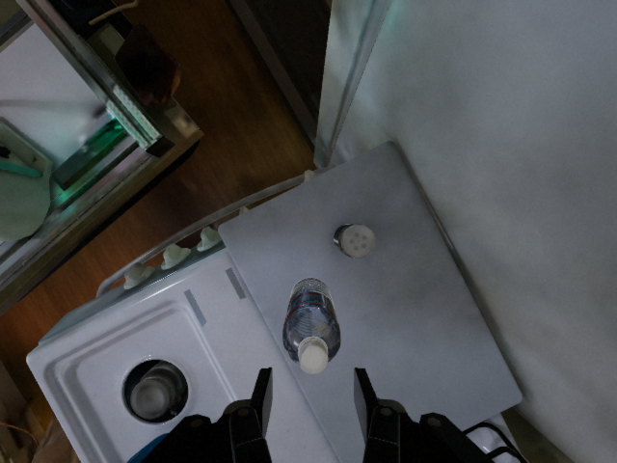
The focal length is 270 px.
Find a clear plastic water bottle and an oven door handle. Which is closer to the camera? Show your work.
Clear plastic water bottle: at (304, 323), depth ≈ 23.6 cm
Oven door handle: at (244, 202), depth ≈ 55.4 cm
Compare the depths: 23.6 < 55.4
Answer: clear plastic water bottle
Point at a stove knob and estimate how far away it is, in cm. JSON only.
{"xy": [175, 254], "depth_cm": 46.1}
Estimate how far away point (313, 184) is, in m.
0.400
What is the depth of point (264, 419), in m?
0.136
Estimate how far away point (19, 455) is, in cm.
119.8
